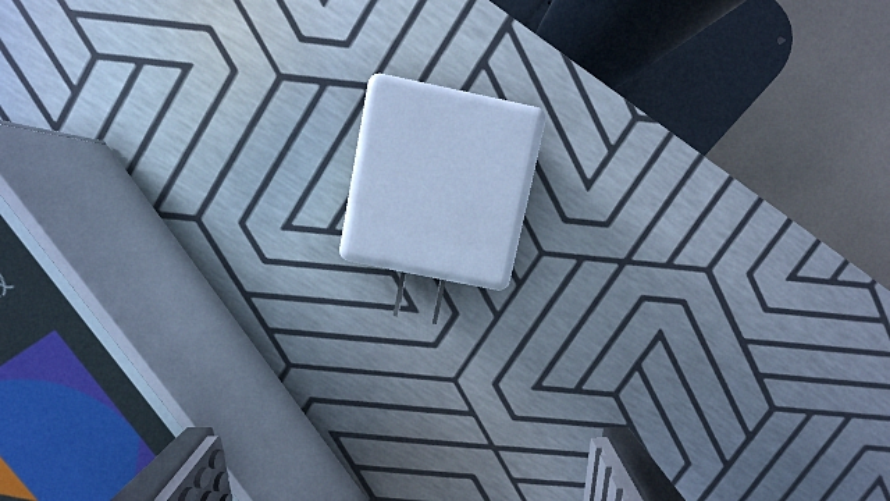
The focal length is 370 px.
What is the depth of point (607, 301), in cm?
13.6
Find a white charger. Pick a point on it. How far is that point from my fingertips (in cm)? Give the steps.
Where the fingertips would meet: at (411, 454), depth ≈ 7.9 cm
White charger: at (449, 164), depth ≈ 10.0 cm
Ahead = object depth − fingertip depth = 10.0 − 7.9 = 2.1 cm
Right of the fingertips ≈ 0.8 cm
Down from the fingertips ≈ -6.6 cm
Total distance = √(ahead² + right² + down²) = √(2.1² + 0.8² + (-6.6)²) = 7.0 cm
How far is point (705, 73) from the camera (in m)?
0.592
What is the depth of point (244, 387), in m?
0.118
